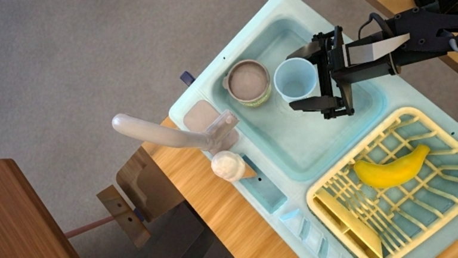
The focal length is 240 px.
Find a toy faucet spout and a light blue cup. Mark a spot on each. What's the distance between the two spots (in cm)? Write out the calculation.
Toy faucet spout: pixel (164, 139), depth ≈ 23.2 cm
Light blue cup: pixel (294, 80), depth ≈ 33.8 cm
Offset in the image plane ≈ 17.0 cm
Depth offset = 33.8 − 23.2 = 10.6 cm
Straight-line distance = √(offset in the image plane² + depth offset²) = √(17.0² + 10.6²) = 20.0 cm
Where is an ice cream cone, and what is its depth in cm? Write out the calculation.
Position in the image: (225, 167)
Edge pixels: (216, 153), (241, 178)
Apparent size = √((241 − 216)² + (178 − 153)²) = 35 px
True size ≈ 4.9 cm
Depth = focal length × true size ÷ apparent size = 240 × 4.9 ÷ 35 = 33.6 cm
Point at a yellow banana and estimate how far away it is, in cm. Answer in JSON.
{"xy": [389, 174], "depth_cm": 33.0}
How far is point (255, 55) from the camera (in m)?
0.419
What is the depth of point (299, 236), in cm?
32.8
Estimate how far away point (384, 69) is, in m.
0.227
